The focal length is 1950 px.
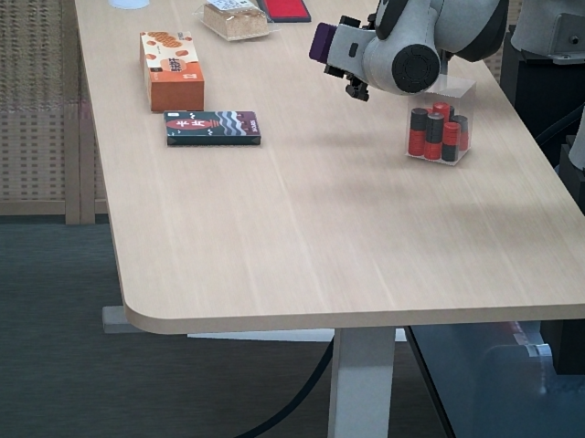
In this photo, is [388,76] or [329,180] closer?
[388,76]

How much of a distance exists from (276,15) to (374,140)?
54.3 centimetres

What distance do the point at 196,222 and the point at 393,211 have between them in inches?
11.62

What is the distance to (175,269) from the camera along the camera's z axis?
2682 millimetres

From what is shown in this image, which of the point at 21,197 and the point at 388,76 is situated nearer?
the point at 388,76

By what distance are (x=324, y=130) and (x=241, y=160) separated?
18.0 centimetres

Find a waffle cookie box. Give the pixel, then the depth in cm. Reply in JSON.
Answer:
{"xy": [180, 68], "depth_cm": 319.8}

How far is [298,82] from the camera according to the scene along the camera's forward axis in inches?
130.26

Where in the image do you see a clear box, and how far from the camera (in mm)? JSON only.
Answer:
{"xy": [451, 102], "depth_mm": 2988}

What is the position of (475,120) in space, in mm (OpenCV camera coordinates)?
(300, -161, 3196)

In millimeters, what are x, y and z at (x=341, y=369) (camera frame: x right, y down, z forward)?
(69, 213, 2768)

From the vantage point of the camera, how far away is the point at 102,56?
3.375 meters

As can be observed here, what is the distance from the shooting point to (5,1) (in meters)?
4.149

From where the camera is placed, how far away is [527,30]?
11.380 ft

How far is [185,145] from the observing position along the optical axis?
120.26 inches

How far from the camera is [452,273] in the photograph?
271.0 centimetres

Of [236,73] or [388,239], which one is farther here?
[236,73]

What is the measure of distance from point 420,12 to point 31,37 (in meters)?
1.619

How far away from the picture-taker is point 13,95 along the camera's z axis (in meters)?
4.247

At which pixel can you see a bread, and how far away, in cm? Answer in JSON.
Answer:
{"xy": [240, 19], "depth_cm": 345.8}
